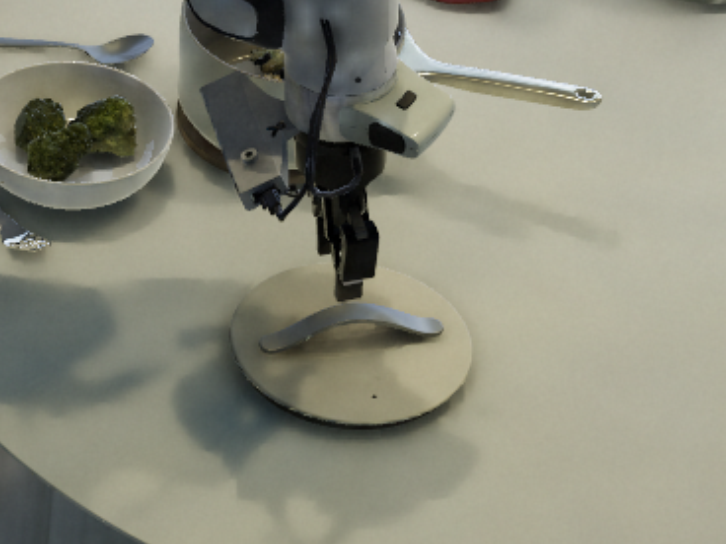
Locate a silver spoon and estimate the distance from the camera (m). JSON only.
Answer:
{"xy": [135, 44], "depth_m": 3.028}

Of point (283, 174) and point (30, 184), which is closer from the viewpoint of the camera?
point (283, 174)

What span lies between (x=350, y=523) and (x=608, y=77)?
66.6 cm

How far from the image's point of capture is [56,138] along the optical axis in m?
2.85

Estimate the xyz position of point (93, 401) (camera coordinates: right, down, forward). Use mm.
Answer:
(-219, 105, 2664)

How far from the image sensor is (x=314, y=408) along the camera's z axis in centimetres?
265.8

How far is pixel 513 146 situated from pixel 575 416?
36.2cm

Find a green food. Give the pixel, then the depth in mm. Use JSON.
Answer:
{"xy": [111, 127], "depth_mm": 2869}

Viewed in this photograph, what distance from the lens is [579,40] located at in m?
3.12

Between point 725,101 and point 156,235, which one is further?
point 725,101

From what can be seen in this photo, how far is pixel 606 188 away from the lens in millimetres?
2946

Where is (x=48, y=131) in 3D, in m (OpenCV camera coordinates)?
(-0.276, -0.124, 2.871)

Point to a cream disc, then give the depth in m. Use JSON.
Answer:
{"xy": [312, 338], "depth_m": 2.722}

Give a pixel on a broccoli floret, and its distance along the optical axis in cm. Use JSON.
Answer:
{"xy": [60, 156], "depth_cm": 283.7}

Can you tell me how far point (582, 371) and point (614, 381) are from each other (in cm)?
2.8

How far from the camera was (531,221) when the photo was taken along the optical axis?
9.510ft

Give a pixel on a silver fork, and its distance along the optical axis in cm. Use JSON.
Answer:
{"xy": [16, 237], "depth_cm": 281.1}

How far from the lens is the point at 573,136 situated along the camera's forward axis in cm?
300.0

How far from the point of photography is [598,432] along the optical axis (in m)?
2.69

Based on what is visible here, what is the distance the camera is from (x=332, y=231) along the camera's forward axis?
2621 millimetres

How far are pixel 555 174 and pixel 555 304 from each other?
18.2cm

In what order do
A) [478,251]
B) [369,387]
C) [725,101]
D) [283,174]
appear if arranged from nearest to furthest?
1. [283,174]
2. [369,387]
3. [478,251]
4. [725,101]
